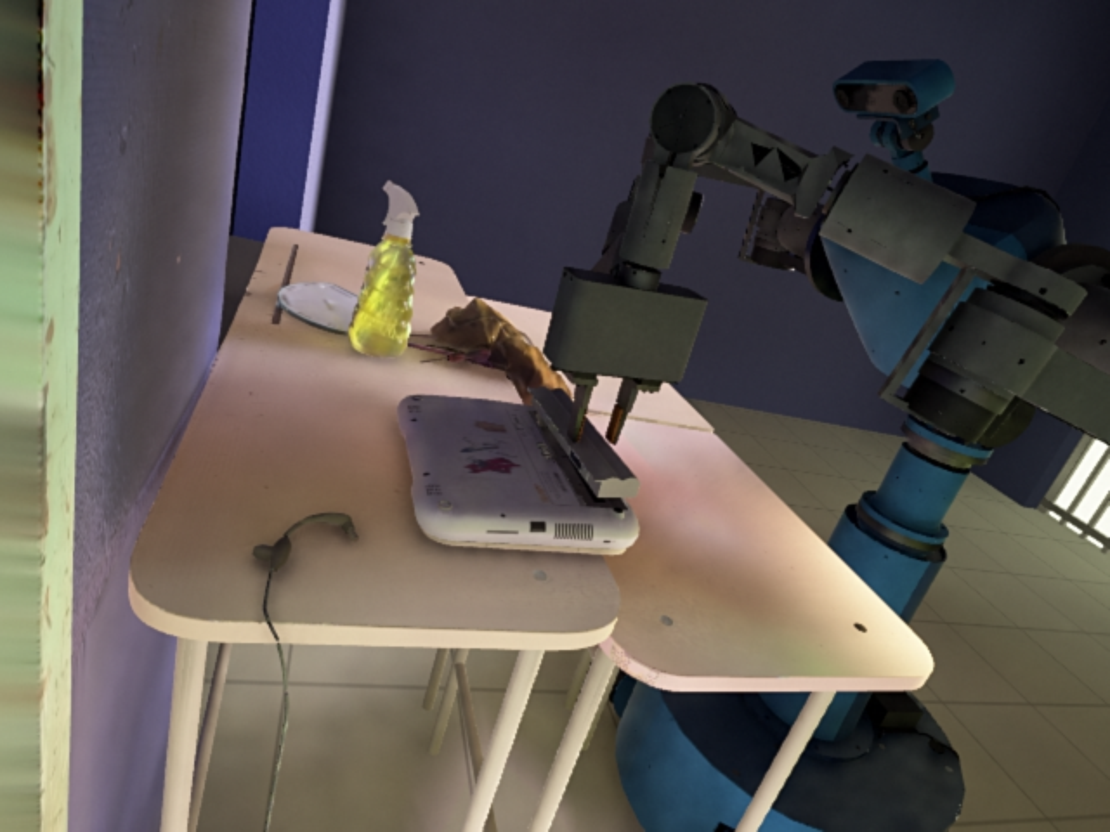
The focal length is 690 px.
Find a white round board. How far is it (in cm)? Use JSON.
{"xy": [321, 312], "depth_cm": 101.3}
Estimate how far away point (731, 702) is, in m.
1.195
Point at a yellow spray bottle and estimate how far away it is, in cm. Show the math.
Pixel: (372, 319)
Opposite edges: (372, 356), (402, 237)
Size in pixels = sqrt((402 - 372)**2 + (356 - 237)**2) = 123 px
Actual size ~ 16.0 cm
Depth = focal length * actual size / size in pixels = 690 * 16.0 / 123 = 89.8 cm
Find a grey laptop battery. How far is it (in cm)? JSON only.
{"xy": [616, 475], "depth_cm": 62.9}
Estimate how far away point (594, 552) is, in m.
0.629
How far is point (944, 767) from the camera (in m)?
1.197
